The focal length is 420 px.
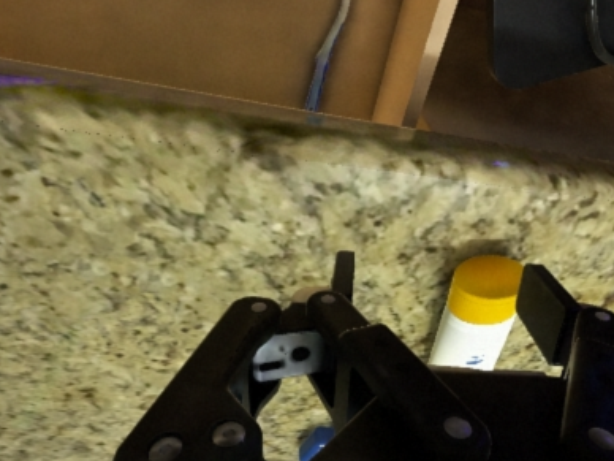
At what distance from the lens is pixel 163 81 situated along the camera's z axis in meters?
0.312

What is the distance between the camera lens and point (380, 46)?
0.299m

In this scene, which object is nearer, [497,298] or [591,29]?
[497,298]

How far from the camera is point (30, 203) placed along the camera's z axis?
20.1 centimetres

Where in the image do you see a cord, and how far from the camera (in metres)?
(598,48), 0.254 metres

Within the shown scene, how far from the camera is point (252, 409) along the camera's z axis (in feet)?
0.364

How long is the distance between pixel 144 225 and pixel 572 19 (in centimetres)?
29.3

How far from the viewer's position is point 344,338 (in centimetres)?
9.6

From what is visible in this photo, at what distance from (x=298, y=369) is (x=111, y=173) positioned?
4.90 inches

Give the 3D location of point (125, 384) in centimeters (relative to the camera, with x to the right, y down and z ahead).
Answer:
(-11.3, 10.0, 28.9)

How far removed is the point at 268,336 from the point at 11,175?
14.4 cm

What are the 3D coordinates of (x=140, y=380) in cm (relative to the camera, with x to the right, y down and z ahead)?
(-10.4, 9.8, 28.8)

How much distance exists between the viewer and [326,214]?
212mm

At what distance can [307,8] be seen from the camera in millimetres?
284

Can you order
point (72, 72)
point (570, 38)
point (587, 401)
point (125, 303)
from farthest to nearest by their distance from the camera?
point (570, 38) > point (125, 303) > point (72, 72) > point (587, 401)

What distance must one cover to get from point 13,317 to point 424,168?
0.740 ft

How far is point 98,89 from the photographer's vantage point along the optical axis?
0.605 feet

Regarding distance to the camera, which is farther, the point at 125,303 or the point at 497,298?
the point at 125,303
